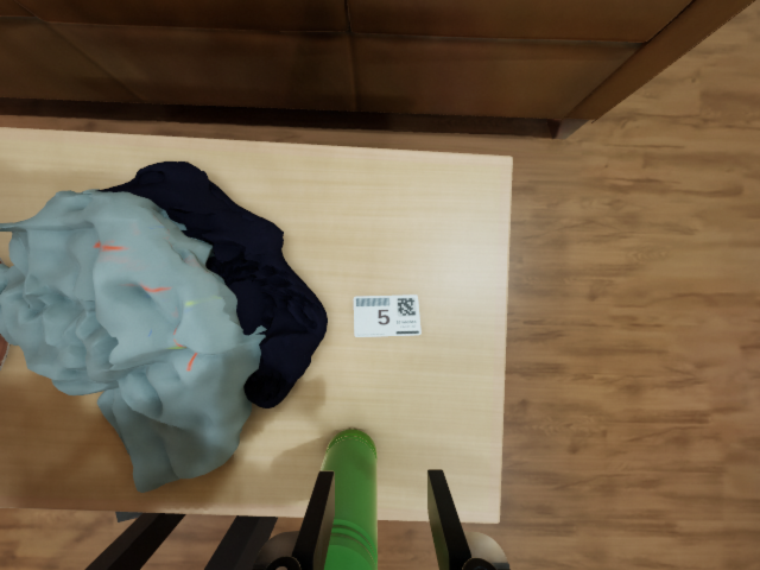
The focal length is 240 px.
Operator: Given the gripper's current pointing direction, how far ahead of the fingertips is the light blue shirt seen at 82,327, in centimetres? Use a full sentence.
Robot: For the fingertips to be even with the light blue shirt seen at 82,327, the arm must advance 9.9 centimetres.
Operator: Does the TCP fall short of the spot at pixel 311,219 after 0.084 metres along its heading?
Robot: yes
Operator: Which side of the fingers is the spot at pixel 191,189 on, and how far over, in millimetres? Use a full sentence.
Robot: Taken left-right from the claw, the spot at pixel 191,189 is located 217 millimetres left.
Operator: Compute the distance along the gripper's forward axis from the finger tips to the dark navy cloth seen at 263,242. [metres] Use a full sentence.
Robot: The forward offset of the dark navy cloth seen at 263,242 from the gripper's fingertips along the approach axis is 0.177 metres.
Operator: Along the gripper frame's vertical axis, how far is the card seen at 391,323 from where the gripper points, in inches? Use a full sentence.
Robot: The up/down move of the end effector in its own frame that lines it up with the card seen at 391,323 is 1.9 inches up.
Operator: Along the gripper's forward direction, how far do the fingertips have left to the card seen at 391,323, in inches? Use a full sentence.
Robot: The axial distance from the jaws to the card seen at 391,323 is 8.0 inches.
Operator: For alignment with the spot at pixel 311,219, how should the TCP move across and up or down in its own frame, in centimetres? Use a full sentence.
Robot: The sideways and vertical offset from the gripper's axis to the spot at pixel 311,219 is 9.1 centimetres left and 18.6 centimetres up.
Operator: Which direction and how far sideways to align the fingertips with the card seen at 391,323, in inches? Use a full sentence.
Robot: With respect to the gripper tips, the lateral displacement of the card seen at 391,323 is 0.6 inches right.
